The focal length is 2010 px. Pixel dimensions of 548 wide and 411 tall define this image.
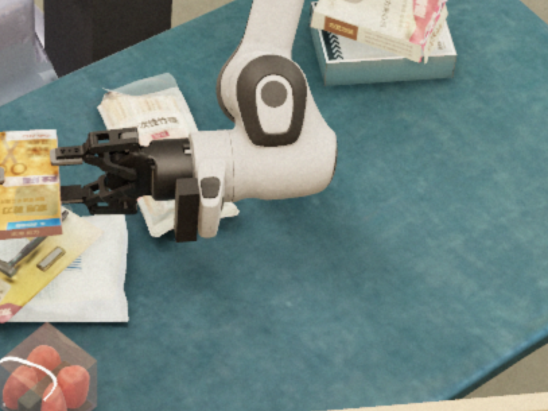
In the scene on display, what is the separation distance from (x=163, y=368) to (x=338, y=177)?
0.39m

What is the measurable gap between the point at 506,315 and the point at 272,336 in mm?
305

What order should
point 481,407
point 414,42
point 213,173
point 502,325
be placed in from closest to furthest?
point 481,407, point 213,173, point 502,325, point 414,42

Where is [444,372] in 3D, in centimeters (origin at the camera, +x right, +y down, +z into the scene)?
(21.4, 20.9, 251.7)

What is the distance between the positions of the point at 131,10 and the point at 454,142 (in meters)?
0.55

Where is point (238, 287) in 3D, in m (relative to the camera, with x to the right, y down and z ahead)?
(-0.045, 0.105, 2.580)

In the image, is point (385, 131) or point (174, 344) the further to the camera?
point (385, 131)

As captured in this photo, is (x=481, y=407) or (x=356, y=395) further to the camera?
(x=356, y=395)

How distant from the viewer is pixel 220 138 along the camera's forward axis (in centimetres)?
243.0

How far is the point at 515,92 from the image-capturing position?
2830mm

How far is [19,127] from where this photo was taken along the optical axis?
8.941 ft

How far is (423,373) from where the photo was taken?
251.4cm

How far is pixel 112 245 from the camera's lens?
2578mm

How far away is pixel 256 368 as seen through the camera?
2502mm

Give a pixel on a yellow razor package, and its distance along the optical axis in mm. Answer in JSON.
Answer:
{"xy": [46, 259], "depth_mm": 2541}

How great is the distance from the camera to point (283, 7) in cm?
251.8

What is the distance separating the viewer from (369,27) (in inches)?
109.30

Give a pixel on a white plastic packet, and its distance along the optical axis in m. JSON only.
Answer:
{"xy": [100, 266], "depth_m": 2.554}

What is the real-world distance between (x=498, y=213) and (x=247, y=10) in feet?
1.62
